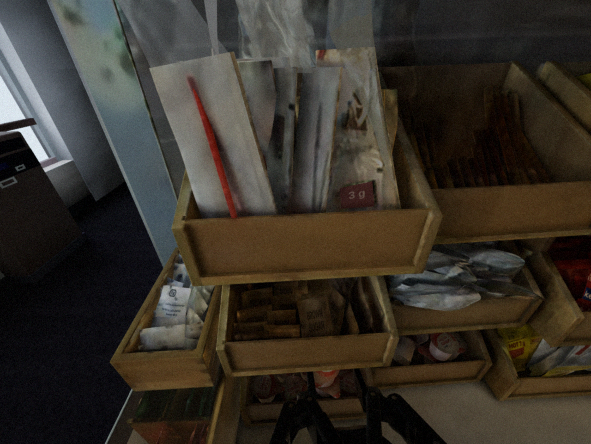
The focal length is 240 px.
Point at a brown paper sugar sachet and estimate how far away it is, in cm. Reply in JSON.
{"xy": [317, 306], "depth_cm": 24.3}
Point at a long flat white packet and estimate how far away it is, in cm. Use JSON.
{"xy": [192, 65], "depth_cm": 10.1}
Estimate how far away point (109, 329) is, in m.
1.411
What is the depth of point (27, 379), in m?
1.193
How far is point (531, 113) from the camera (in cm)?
24.8
